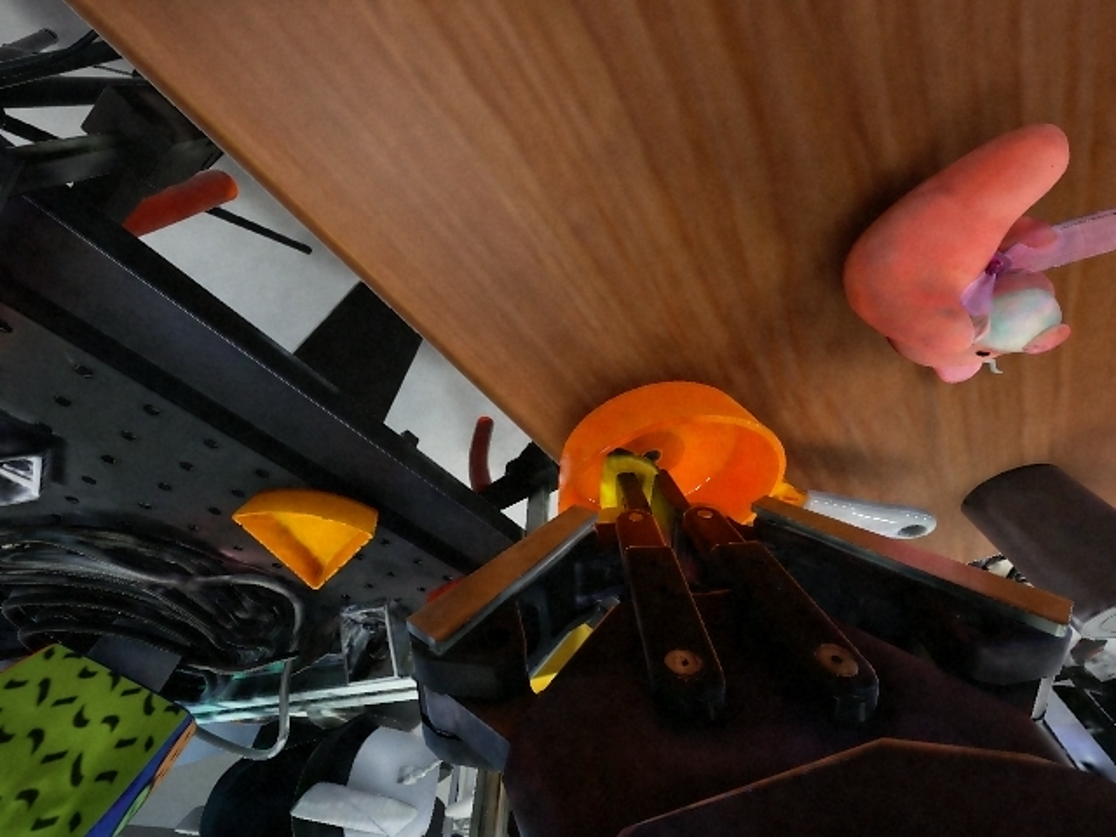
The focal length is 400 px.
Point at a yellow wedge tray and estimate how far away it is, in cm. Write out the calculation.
Position in the image: (328, 525)
Endpoints: (275, 488), (351, 556)
Span in pixels = sqrt((351 - 275)^2 + (556 - 488)^2) = 102 px
True span: about 5.3 cm
Depth = focal length * true span / span in pixels = 400 * 5.3 / 102 = 20.8 cm
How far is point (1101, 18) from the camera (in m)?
0.096
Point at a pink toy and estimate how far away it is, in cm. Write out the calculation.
Position in the image: (952, 234)
Endpoints: (929, 178), (1046, 350)
Span in pixels = sqrt((1046 - 929)^2 + (350 - 178)^2) = 208 px
True span: about 5.4 cm
Depth = focal length * true span / span in pixels = 400 * 5.4 / 208 = 10.4 cm
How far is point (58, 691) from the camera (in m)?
0.202
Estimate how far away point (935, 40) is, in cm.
9.8
